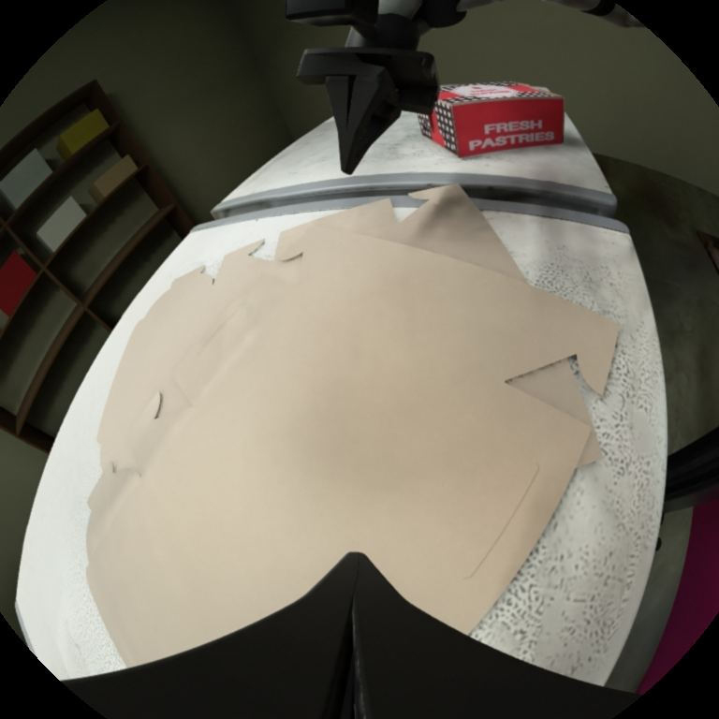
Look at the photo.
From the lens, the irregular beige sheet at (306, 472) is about 16 cm away.
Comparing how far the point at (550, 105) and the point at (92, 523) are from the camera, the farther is the point at (550, 105).
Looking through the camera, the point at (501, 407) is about 15 cm away.
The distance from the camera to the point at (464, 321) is 18 cm.
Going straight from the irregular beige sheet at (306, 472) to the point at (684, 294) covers 189 cm.
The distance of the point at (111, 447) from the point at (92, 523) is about 8 cm.
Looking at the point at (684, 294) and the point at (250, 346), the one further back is the point at (684, 294).
